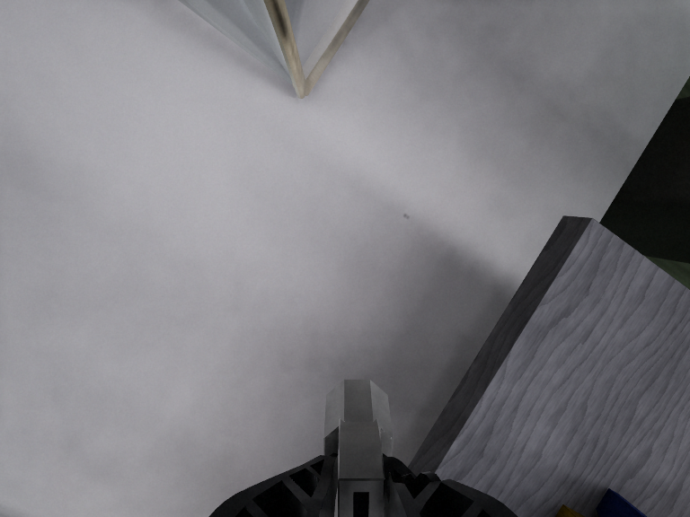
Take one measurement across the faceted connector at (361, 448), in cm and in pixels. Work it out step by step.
True size ≈ 1.6 cm
Edges: (324, 448), (392, 448)
Size in the image = 392 - 324 = 68 px
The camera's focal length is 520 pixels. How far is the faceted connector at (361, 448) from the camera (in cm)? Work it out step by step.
Distance = focal length * true size / size in the image = 520 * 1.6 / 68 = 12.2 cm
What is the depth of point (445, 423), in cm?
18.1
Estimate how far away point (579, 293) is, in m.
0.17
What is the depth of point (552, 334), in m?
0.17
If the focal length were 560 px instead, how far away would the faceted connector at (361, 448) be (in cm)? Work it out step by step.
Distance = focal length * true size / size in the image = 560 * 1.6 / 68 = 13.2 cm
